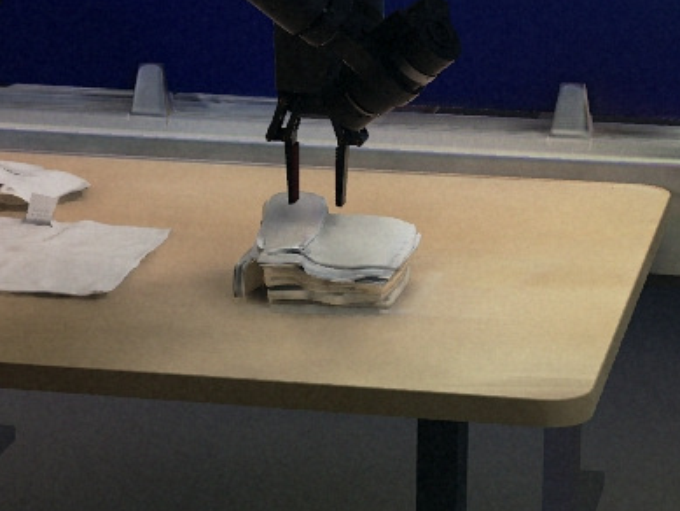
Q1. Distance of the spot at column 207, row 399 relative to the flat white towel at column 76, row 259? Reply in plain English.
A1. It comes to 0.46 meters.

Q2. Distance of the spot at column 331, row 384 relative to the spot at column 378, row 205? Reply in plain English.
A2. It comes to 0.73 meters.

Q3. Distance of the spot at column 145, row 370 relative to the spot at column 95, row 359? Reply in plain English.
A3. It comes to 0.07 meters.

